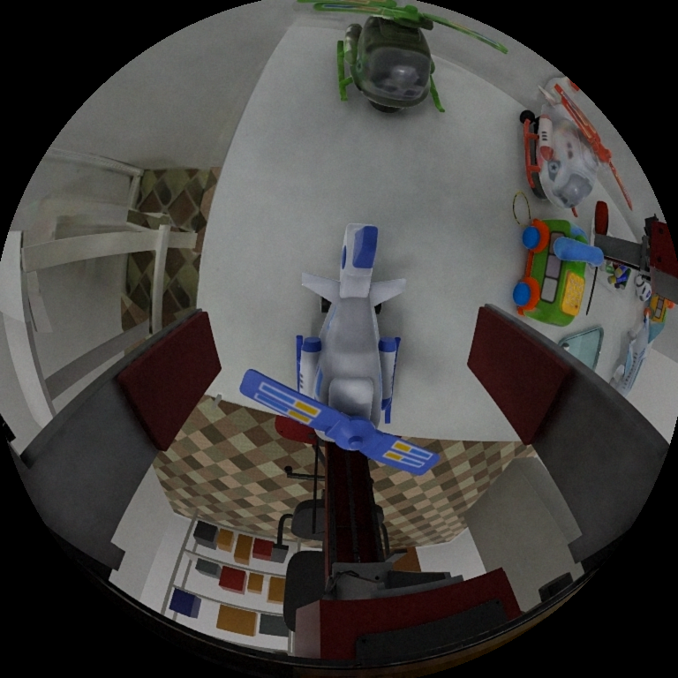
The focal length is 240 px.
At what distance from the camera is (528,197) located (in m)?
0.184

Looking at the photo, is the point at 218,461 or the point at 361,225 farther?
the point at 218,461

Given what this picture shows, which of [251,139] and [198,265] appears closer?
[251,139]

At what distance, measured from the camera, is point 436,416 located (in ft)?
0.913

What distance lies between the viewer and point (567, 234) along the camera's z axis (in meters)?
0.144

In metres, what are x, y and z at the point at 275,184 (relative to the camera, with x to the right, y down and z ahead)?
(-0.058, -0.141, 0.183)

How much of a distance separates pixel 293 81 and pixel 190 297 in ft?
3.781

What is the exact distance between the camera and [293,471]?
148.4 centimetres

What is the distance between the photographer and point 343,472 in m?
0.698

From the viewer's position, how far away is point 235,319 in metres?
0.225

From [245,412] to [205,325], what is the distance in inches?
54.77

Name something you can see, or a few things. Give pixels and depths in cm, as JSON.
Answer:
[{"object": "blue toy handset", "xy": [562, 250], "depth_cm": 14.0}, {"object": "green toy phone", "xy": [548, 274], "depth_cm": 17.4}, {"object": "green toy helicopter", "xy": [378, 79], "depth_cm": 10.1}]

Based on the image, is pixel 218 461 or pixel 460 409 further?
pixel 218 461

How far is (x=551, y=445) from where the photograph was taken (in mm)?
37

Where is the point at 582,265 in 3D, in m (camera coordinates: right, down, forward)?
(0.256, -0.077, 0.149)

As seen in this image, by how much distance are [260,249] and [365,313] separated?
0.119 m

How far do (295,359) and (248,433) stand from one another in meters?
1.353

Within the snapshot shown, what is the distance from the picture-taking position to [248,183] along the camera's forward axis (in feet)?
0.590
